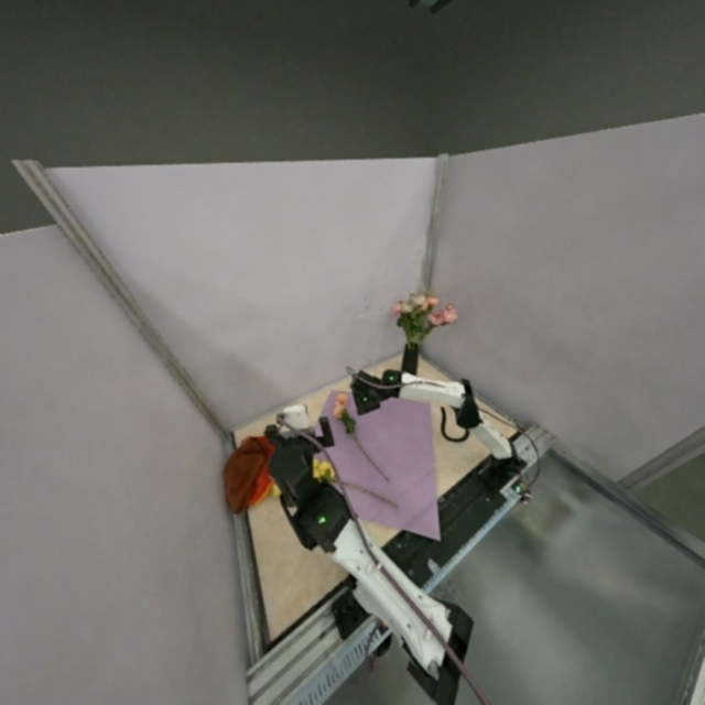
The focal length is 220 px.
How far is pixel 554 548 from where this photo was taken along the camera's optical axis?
26.78 inches

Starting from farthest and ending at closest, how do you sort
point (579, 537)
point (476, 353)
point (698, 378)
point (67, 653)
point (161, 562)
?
point (476, 353), point (579, 537), point (698, 378), point (161, 562), point (67, 653)

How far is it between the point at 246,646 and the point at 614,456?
1278 mm

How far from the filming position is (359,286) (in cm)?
102.9

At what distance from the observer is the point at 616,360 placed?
67.7 cm

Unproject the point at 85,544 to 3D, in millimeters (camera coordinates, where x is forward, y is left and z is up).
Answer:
(297, 364, -262)

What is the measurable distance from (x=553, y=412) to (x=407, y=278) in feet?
2.863

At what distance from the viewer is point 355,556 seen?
324mm

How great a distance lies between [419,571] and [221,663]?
49.8 cm

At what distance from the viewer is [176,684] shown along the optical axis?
0.343 m

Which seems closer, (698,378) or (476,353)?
(698,378)

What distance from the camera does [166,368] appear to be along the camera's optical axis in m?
0.759

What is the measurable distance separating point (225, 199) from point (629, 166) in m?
1.063

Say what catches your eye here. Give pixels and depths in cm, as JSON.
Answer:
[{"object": "peach peony spray", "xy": [344, 414], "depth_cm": 100.8}, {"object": "pink peony spray", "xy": [435, 322], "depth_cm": 97.5}]

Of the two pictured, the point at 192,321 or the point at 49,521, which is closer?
the point at 49,521

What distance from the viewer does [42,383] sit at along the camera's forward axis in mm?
326

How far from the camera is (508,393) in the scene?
1.031m

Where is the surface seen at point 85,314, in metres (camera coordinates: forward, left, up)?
(0.473, 0.581, 0.083)
